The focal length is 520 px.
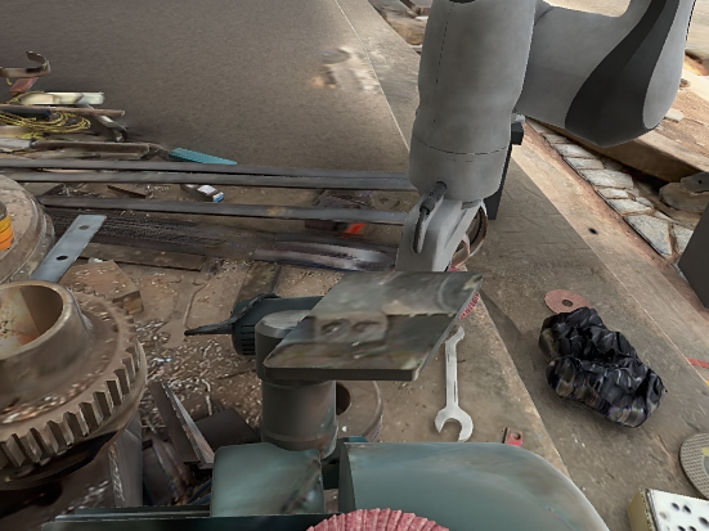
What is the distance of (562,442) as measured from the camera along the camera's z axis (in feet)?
1.923

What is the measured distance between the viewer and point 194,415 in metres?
0.537

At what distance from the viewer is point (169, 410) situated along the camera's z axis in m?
0.442

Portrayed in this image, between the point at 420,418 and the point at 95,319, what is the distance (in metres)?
0.327

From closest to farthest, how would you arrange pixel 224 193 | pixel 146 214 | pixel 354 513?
pixel 354 513 < pixel 146 214 < pixel 224 193

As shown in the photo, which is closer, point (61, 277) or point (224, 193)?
point (61, 277)

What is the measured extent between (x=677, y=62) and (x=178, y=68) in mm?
1366

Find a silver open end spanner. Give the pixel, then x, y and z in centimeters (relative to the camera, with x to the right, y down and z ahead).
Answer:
(466, 424), at (11.3, 16.1, 53.6)

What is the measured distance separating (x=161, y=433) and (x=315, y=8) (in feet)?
6.930

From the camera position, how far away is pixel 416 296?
30.6cm

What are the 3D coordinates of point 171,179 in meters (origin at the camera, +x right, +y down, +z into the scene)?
(-0.255, -0.120, 0.720)

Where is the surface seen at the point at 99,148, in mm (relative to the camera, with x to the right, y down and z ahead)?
(-480, -220, 965)

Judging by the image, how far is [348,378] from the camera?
10.40 inches

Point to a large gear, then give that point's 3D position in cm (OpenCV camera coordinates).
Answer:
(54, 374), at (-21.0, 7.7, 36.1)

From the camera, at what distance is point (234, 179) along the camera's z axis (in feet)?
2.338

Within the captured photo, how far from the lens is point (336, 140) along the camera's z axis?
3.631 feet

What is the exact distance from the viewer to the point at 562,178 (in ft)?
4.684

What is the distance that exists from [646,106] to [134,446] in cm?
51.9

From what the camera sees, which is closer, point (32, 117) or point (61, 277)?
point (61, 277)
